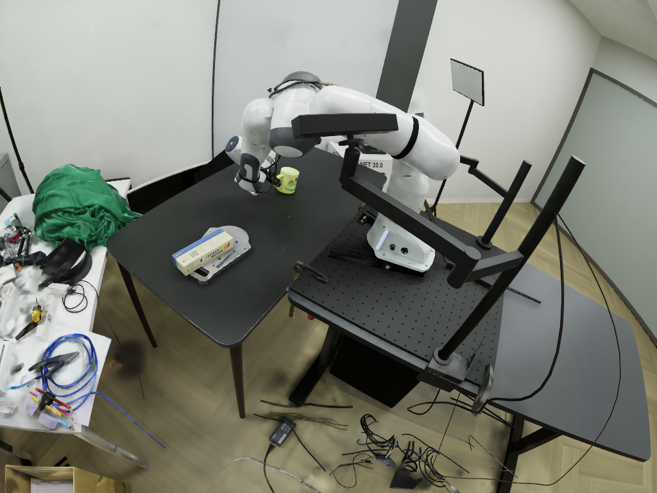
the green cloth near (85, 196) depth: 3.0 ft
relative depth the yellow green mug near (286, 175) wrt the silver metal plate near (239, 248): 0.9 ft
the point at (424, 391) distance from the silver metal plate near (239, 248): 4.2 ft
the point at (441, 123) camera depth: 8.0 ft
distance to the point at (424, 391) minus distance to the point at (413, 129): 3.0 ft
distant one of the point at (57, 438), the point at (107, 19): the point at (107, 19)
